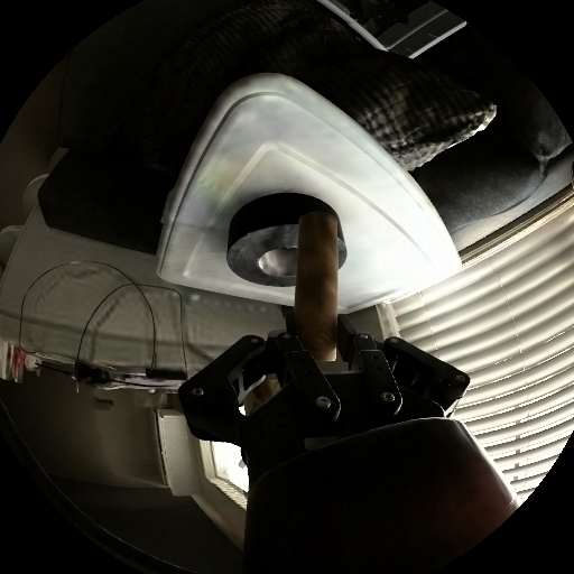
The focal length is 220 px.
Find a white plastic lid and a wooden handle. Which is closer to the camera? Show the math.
White plastic lid: pixel (242, 167), depth ~ 18.9 cm
Wooden handle: pixel (320, 329), depth ~ 14.8 cm
Comparison: 14.8 < 18.9
Closer to the camera: wooden handle
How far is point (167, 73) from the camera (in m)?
0.221
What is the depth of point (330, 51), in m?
0.161
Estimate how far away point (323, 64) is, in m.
0.162
